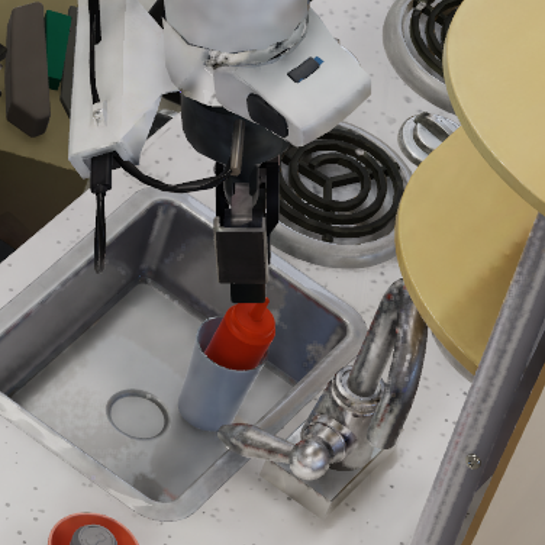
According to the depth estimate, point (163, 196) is 2.82 meters from the camera.
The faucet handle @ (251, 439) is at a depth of 2.65 meters.
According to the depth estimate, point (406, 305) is 2.54 meters from the camera.
